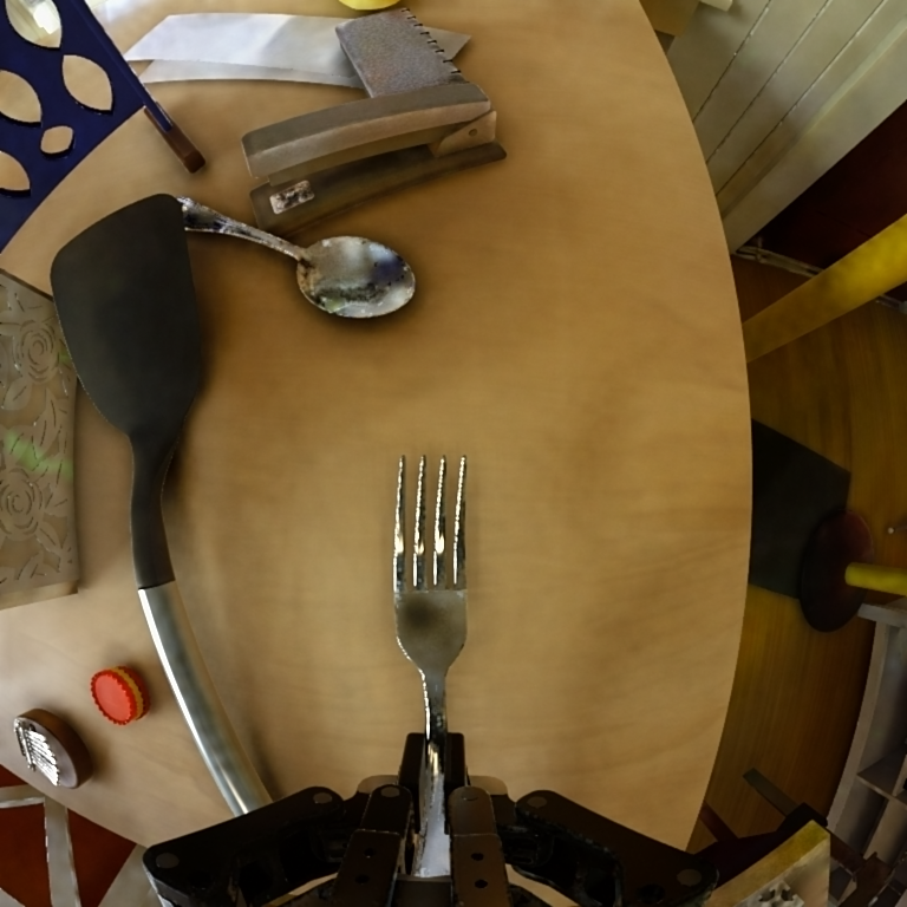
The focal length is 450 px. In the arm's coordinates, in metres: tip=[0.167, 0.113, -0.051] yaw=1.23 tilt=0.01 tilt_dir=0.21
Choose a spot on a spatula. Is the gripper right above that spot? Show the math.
Spatula: at (148, 326)
Going straight down, the gripper lands at: (438, 708)
Offset right in the picture ≈ -0.138 m
Offset up in the picture ≈ 0.175 m
Picture right, in the arm's axes = (cos(yaw), sin(yaw)) = (cos(1.23), sin(1.23)) = (0.334, 0.942)
Picture up, in the arm's axes = (-sin(yaw), cos(yaw)) = (-0.942, 0.334)
Move = offset right · picture right + offset up · picture up = -0.138 · (0.334, 0.942) + 0.175 · (-0.942, 0.334) = (-0.211, -0.072) m
New position = tip + move = (0.167, 0.113) + (-0.211, -0.072) = (-0.044, 0.041) m
Distance to move = √((-0.211)² + (-0.072)²) = 0.223 m
Lined up (within 0.02 m)? 0.223 ≥ 0.02, so no
